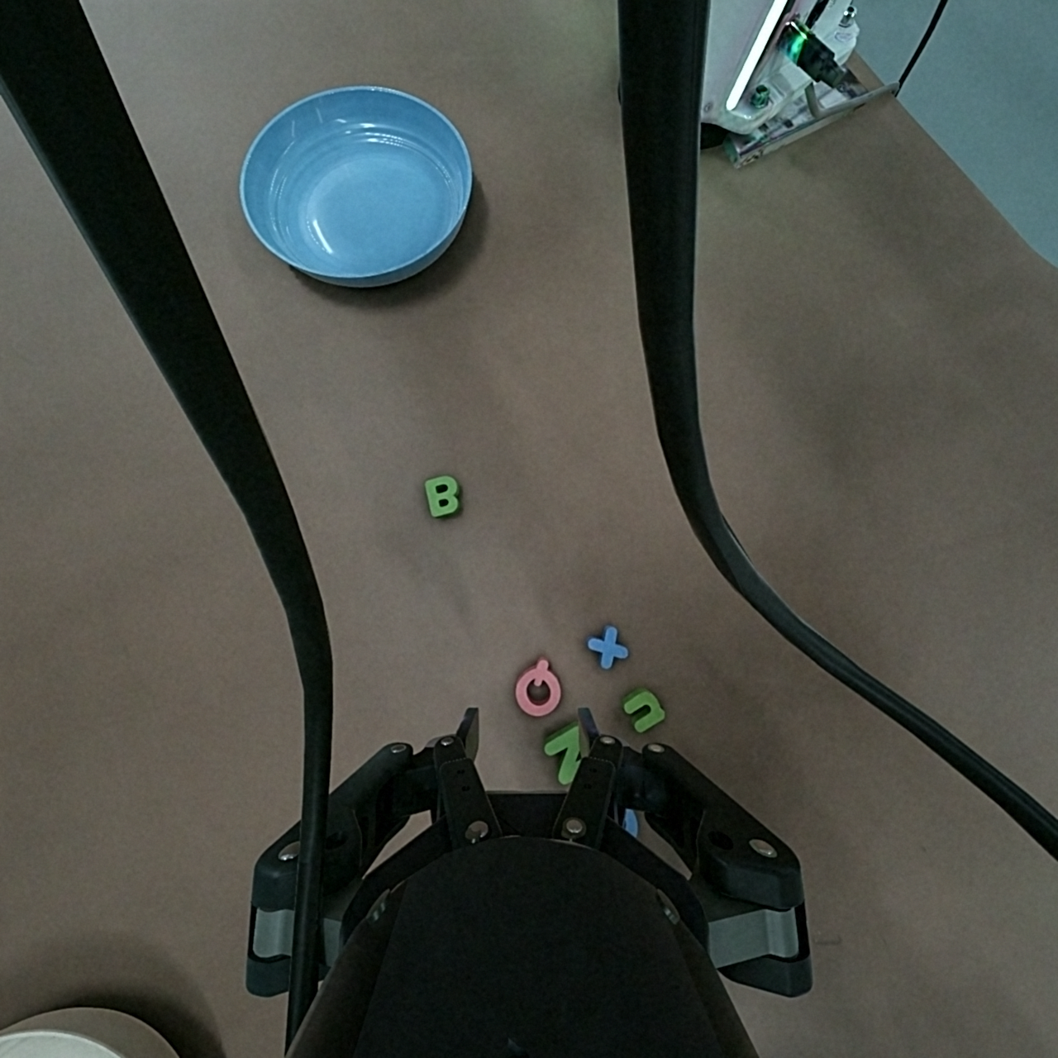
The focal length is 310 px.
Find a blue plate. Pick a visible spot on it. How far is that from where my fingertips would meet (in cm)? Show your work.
Where the fingertips would meet: pixel (526, 721), depth ≈ 17.9 cm
Blue plate: pixel (333, 191), depth ≈ 29.2 cm
Ahead = object depth - fingertip depth = 29.2 - 17.9 = 11.3 cm
Right of the fingertips ≈ -18.3 cm
Down from the fingertips ≈ -43.0 cm
Straight-line distance = sqrt(ahead^2 + right^2 + down^2) = sqrt(11.3^2 + (-18.3)^2 + (-43.0)^2) = 48.1 cm
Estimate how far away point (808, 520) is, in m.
0.26
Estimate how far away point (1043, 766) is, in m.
0.23
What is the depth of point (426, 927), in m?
0.04
